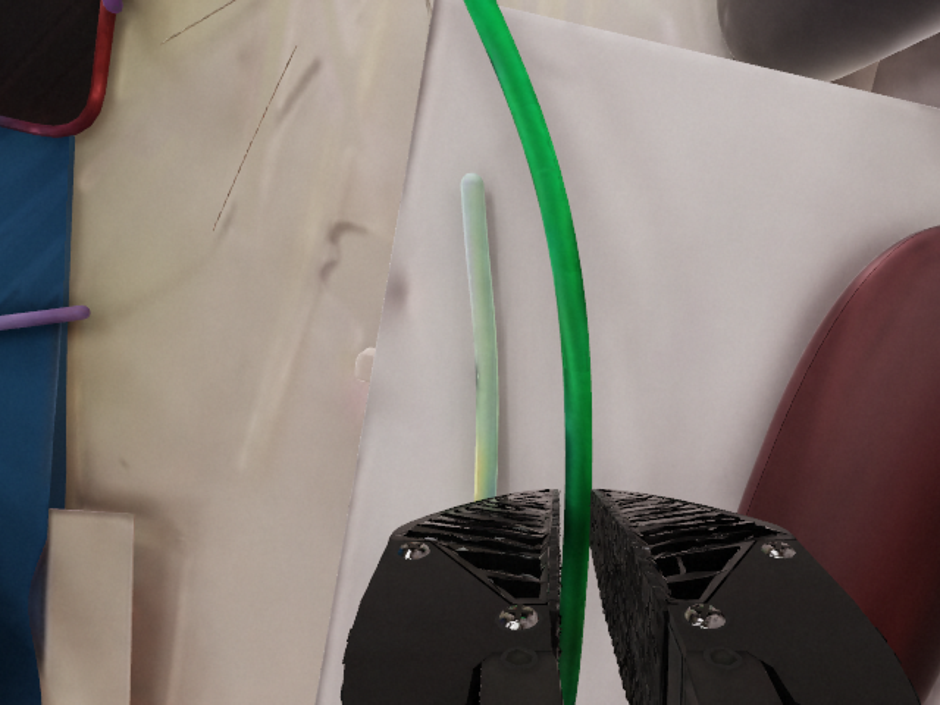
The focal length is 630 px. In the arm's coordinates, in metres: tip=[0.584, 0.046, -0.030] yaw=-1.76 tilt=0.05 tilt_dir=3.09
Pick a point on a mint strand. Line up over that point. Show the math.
Mint strand: at (488, 482)
Going straight down, the gripper lands at: (563, 458)
Gap right in the picture: about -0.021 m
Gap up in the picture: about -0.005 m
Picture right, in the arm's axes = (cos(yaw), sin(yaw)) = (cos(-1.76), sin(-1.76)) = (-0.188, -0.982)
Picture up, in the arm's axes = (-sin(yaw), cos(yaw)) = (0.982, -0.188)
Move = gap right * picture right + gap up * picture up = -0.021 * (-0.188, -0.982) + (-0.005) * (0.982, -0.188) = (-0.001, 0.022) m
New position = tip + move = (0.584, 0.046) + (-0.001, 0.022) = (0.583, 0.068) m
Distance to move = sqrt((-0.001)^2 + 0.022^2) = 0.022 m
Already lined up (within 0.02 m)? 0.022 >= 0.02, so no
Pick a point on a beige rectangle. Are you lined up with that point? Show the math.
Beige rectangle: at (99, 638)
Going straight down, the gripper lands at: (563, 458)
Gap right in the picture: about -0.194 m
Gap up in the picture: about -0.104 m
Picture right, in the arm's axes = (cos(yaw), sin(yaw)) = (cos(-1.76), sin(-1.76)) = (-0.188, -0.982)
Picture up, in the arm's axes = (-sin(yaw), cos(yaw)) = (0.982, -0.188)
Move = gap right * picture right + gap up * picture up = -0.194 * (-0.188, -0.982) + (-0.104) * (0.982, -0.188) = (-0.066, 0.210) m
New position = tip + move = (0.584, 0.046) + (-0.066, 0.210) = (0.518, 0.256) m
Distance to move = sqrt((-0.066)^2 + 0.210^2) = 0.220 m
Lined up (within 0.02 m)? 0.220 >= 0.02, so no
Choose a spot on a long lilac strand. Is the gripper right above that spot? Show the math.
Long lilac strand: at (13, 323)
Going straight down, the gripper lands at: (563, 458)
Gap right in the picture: about -0.215 m
Gap up in the picture: about 0.030 m
Picture right, in the arm's axes = (cos(yaw), sin(yaw)) = (cos(-1.76), sin(-1.76)) = (-0.188, -0.982)
Picture up, in the arm's axes = (-sin(yaw), cos(yaw)) = (0.982, -0.188)
Move = gap right * picture right + gap up * picture up = -0.215 * (-0.188, -0.982) + 0.030 * (0.982, -0.188) = (0.070, 0.205) m
New position = tip + move = (0.584, 0.046) + (0.070, 0.205) = (0.654, 0.251) m
Distance to move = sqrt(0.070^2 + 0.205^2) = 0.217 m
Lined up (within 0.02 m)? 0.217 >= 0.02, so no
